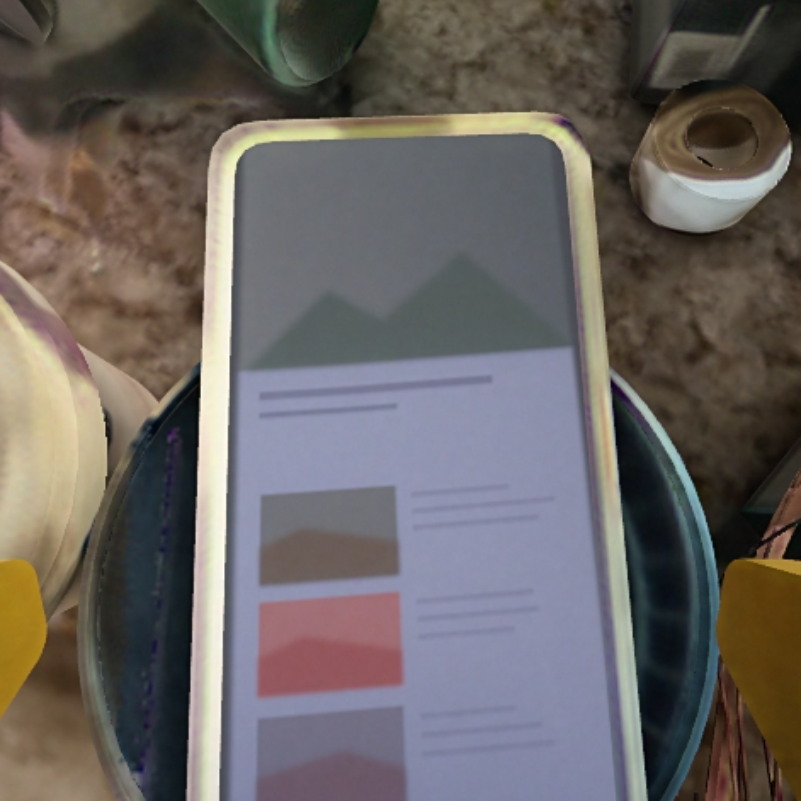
To be aimed dead at the tape roll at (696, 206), I should move in my camera view up.
Measured in the wrist cam image, the surface at (713, 131)'s vertical distance from the end effector's aim line is 9.7 centimetres up.
Horizontally, the tape roll is offset from the gripper to the right.
